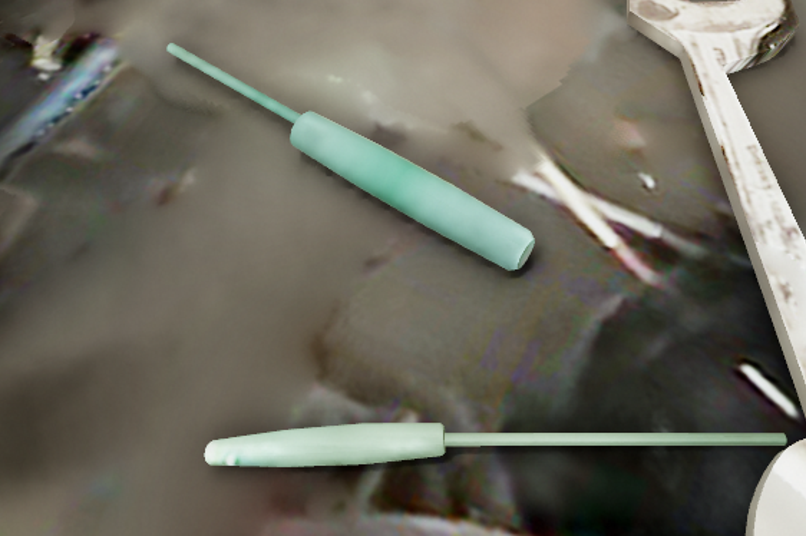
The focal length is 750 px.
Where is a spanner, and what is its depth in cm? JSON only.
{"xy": [710, 32], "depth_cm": 27.7}
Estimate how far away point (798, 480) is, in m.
0.19
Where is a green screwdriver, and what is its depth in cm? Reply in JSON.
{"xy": [504, 251], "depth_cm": 22.8}
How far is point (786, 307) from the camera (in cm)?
21.6
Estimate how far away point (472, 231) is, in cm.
23.1
